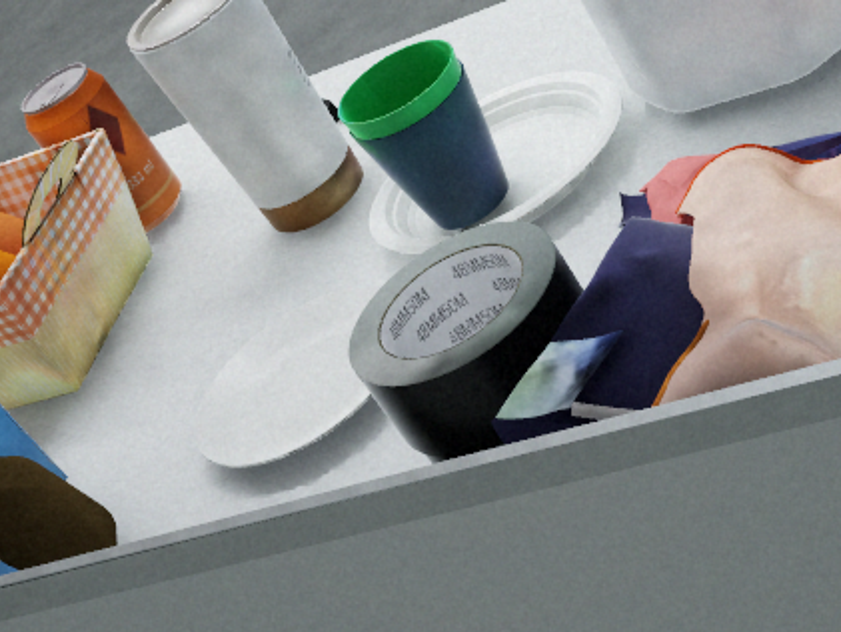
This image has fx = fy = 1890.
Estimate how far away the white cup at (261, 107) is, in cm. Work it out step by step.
Physical size ~ 7.8 cm
Endpoints: (211, 149), (305, 73)
Apparent size = sqrt((305 - 211)**2 + (149 - 73)**2) = 121 px
Distance = focal length * physical size / apparent size = 1890 * 7.8 / 121 = 121.8 cm
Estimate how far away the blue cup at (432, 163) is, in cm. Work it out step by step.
Physical size ~ 6.4 cm
Endpoints: (399, 187), (488, 126)
Apparent size = sqrt((488 - 399)**2 + (187 - 126)**2) = 108 px
Distance = focal length * physical size / apparent size = 1890 * 6.4 / 108 = 112.0 cm
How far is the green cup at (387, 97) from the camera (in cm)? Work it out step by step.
Physical size ~ 7.6 cm
Endpoints: (346, 125), (455, 53)
Apparent size = sqrt((455 - 346)**2 + (125 - 53)**2) = 131 px
Distance = focal length * physical size / apparent size = 1890 * 7.6 / 131 = 109.6 cm
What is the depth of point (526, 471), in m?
0.75
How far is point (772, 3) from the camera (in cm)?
103.6
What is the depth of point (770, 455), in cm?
69.7
